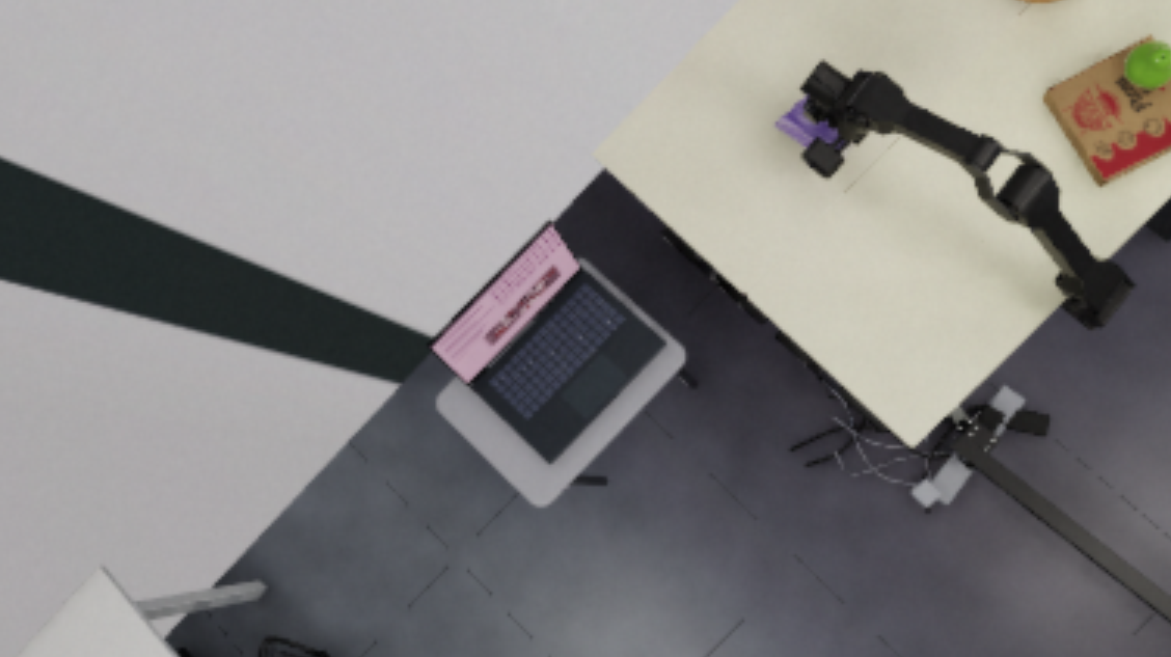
Who's farther from the camera here, the laptop or the brown pizza box at pixel [1116, 135]?
The laptop.
I'm about to grab the laptop. How wide is it?
0.33 meters.
Determine the distance from the brown pizza box at pixel [1116, 135] to the laptop at pixel [574, 344].
0.99 meters.
